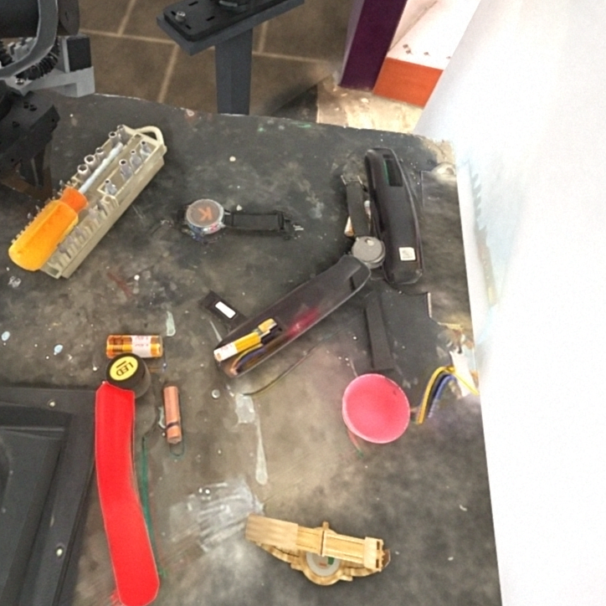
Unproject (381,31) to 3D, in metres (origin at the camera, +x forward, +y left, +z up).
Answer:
(1.472, -0.270, 0.963)

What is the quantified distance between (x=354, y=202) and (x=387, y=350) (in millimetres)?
172

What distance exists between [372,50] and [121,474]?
1.686 meters

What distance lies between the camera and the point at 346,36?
178.0 cm

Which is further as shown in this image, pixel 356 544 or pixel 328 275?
pixel 328 275

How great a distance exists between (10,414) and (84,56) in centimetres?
31.8

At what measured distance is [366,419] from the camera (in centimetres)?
37.6

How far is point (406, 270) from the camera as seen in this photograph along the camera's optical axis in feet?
1.402

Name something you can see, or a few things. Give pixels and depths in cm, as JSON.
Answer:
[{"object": "orange screwdriver", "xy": [53, 223], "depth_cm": 35.6}, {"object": "pink bowl", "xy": [376, 393], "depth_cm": 38.7}, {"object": "gold wristwatch", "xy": [337, 551], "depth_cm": 30.3}, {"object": "black plastic casing", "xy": [397, 269], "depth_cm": 42.6}]

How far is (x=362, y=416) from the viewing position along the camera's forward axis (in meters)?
0.377

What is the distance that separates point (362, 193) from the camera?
0.474m

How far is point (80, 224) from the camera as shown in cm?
38.0

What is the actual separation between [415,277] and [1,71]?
1.244ft

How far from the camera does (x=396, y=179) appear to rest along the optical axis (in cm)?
47.2

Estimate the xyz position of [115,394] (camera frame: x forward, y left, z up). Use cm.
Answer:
(31.4, 15.5, -7.6)

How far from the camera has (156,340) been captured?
14.18 inches

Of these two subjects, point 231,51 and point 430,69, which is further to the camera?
point 430,69

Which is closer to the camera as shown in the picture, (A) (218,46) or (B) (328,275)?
(B) (328,275)
